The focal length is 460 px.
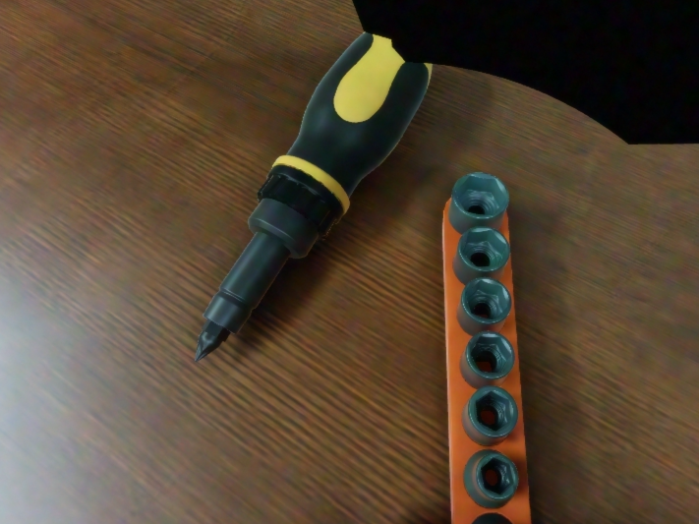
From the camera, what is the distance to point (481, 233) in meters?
0.118

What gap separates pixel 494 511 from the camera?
9.8cm

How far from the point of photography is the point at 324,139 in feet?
0.429

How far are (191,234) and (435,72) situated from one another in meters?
0.107

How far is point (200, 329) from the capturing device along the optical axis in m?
0.136

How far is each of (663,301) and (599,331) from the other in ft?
0.073

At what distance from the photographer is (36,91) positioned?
7.37 inches

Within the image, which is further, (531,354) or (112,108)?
(112,108)

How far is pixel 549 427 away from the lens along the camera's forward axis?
11.3cm

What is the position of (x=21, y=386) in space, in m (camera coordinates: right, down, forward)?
(-0.085, 0.033, 0.134)

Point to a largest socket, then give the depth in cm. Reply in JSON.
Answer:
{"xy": [467, 206], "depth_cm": 13.1}

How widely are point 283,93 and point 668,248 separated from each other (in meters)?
0.142

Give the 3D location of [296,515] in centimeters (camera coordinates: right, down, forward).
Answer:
(-1.2, 5.9, 11.2)

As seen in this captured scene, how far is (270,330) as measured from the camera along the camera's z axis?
13.3 centimetres

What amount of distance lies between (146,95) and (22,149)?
45mm

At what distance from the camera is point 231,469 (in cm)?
11.8

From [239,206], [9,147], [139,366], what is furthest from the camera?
[9,147]

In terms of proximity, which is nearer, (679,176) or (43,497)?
(43,497)
